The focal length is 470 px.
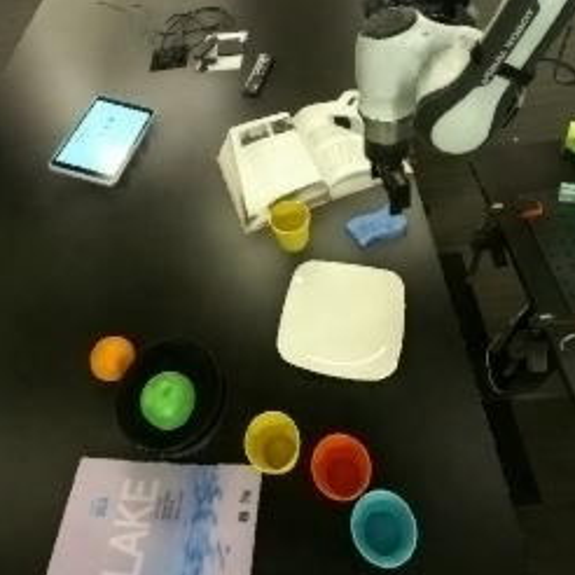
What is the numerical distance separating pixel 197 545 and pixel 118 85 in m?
1.183

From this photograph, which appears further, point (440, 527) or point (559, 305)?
point (559, 305)

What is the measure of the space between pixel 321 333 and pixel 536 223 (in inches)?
17.43

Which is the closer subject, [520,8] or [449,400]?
[520,8]

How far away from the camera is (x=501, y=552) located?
0.690m

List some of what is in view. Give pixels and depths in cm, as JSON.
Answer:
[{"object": "white plate", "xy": [365, 319], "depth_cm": 85.3}, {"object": "blue sponge", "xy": [372, 232], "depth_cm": 91.6}, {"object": "booklet", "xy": [143, 541], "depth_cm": 74.1}, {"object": "light blue cup", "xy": [384, 531], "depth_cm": 71.2}]

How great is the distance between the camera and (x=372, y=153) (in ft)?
2.300

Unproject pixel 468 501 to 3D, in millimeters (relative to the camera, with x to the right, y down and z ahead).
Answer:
(247, 275, 719)

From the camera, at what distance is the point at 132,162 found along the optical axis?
3.704ft

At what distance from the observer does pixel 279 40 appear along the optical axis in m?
1.298

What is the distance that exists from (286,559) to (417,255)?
527 mm

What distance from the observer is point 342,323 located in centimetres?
85.6

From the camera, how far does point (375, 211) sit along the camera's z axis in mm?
961

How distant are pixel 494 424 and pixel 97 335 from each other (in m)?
1.058

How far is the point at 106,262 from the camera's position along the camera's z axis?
0.992m

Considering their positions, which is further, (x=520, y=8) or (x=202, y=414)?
(x=202, y=414)

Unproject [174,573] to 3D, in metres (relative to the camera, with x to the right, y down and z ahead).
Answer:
(-0.156, 0.369, 0.719)

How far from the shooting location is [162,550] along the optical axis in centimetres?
73.4
